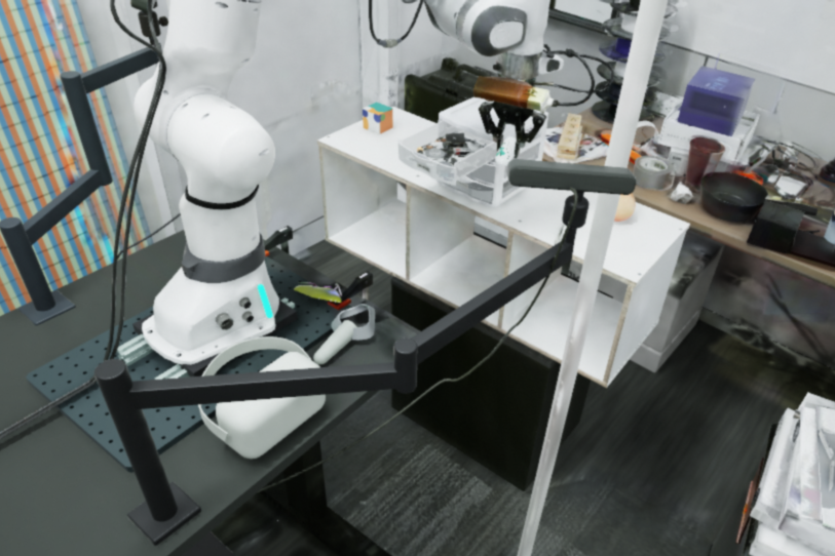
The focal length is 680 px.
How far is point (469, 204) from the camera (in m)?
1.575
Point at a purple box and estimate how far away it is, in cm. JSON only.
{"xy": [699, 108], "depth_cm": 181.9}
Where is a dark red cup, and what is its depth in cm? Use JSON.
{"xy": [698, 163], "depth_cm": 179.4}
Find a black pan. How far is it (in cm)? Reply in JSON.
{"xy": [724, 191], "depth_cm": 185.4}
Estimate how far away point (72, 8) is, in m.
1.616
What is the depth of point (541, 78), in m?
2.593
